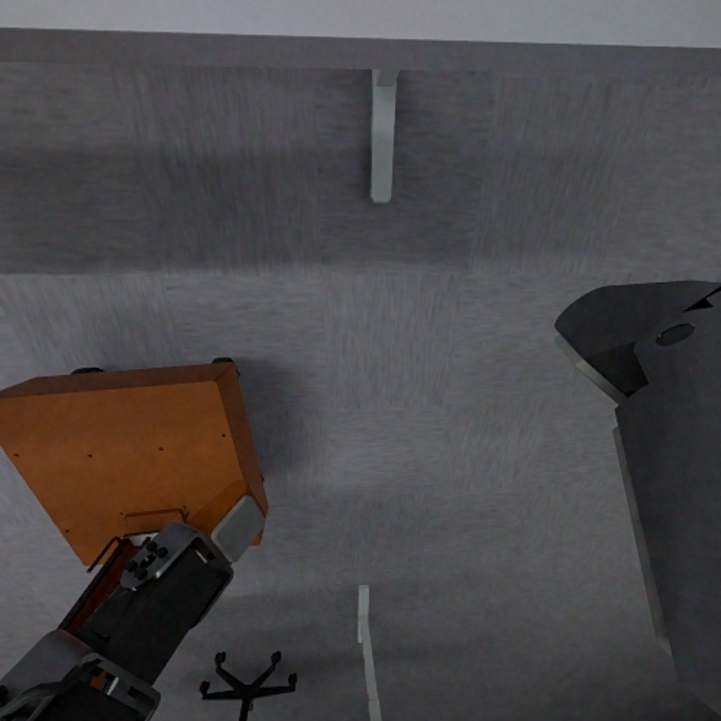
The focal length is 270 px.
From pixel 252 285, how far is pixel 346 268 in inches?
12.39

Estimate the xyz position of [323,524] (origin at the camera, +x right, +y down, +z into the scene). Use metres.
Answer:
(-0.189, 0.836, 1.268)

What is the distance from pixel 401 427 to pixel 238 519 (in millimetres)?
1080

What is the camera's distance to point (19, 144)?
2.400 feet

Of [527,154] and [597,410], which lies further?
[597,410]

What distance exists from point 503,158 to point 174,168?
954 millimetres

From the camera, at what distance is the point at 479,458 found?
126.0cm

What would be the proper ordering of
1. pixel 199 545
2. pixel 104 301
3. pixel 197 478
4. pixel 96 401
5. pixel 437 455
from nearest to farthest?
pixel 199 545 → pixel 96 401 → pixel 197 478 → pixel 104 301 → pixel 437 455

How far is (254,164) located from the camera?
81.7 cm

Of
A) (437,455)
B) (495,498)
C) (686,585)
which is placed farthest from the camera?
(495,498)

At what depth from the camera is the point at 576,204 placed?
97.5 centimetres

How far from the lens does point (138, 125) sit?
2.484 feet

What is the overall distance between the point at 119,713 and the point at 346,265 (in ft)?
3.121

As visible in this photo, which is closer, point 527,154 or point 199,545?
point 199,545

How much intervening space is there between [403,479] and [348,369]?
2.043ft

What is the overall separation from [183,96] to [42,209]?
504mm

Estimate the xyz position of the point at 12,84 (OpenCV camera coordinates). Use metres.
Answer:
(-0.852, -0.661, 0.702)

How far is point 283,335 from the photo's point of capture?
96.7 cm

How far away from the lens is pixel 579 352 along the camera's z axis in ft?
0.227

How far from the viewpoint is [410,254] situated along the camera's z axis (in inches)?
37.28

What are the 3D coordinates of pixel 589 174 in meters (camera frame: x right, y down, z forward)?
(0.718, -0.570, 0.953)

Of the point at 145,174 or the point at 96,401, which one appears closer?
the point at 96,401

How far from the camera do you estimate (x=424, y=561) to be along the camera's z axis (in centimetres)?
144.8
